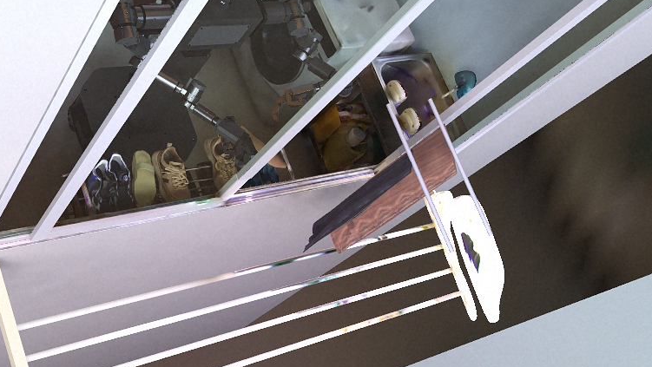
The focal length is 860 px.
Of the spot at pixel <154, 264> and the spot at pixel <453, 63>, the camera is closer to the spot at pixel <154, 264>.
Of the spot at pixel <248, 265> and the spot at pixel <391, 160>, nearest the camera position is the spot at pixel <391, 160>.
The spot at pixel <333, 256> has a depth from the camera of 17.8 feet.
